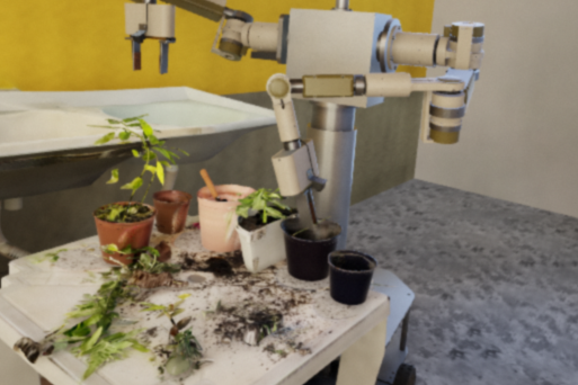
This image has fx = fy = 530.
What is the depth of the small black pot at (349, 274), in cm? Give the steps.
Physical span ≈ 12.0 cm
Opposite edges: (352, 249), (352, 305)
Span in the image = 305 − 249 = 56 px
Distance = focal length × physical span / span in the image = 530 × 12.0 / 56 = 113.6 cm
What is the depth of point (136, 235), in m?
1.169
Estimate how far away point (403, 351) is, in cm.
183.0
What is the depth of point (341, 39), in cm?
151.9
